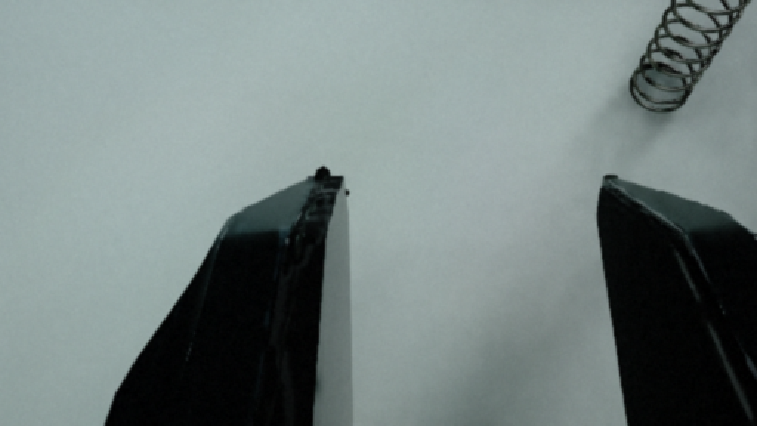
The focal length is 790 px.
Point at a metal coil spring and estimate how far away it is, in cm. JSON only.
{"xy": [745, 3], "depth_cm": 17.4}
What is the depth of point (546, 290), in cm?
19.3
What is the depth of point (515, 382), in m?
0.183
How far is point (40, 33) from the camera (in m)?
0.224
